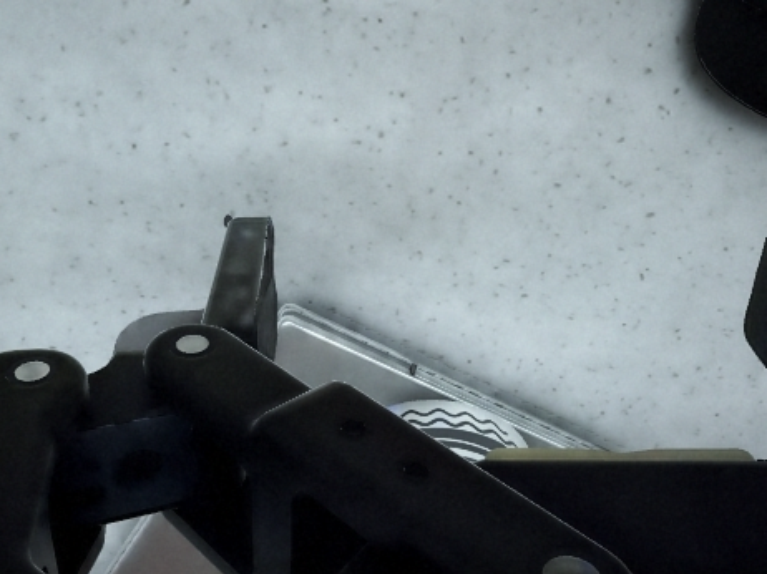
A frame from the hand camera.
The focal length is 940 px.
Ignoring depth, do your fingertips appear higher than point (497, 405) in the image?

Yes.

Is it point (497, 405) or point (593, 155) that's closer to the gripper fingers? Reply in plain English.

Point (593, 155) — that one's closer.

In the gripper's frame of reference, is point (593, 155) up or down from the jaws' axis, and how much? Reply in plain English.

It's 1.3 inches down.

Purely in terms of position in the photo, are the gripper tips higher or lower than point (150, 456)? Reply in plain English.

The gripper tips are higher in the photo.

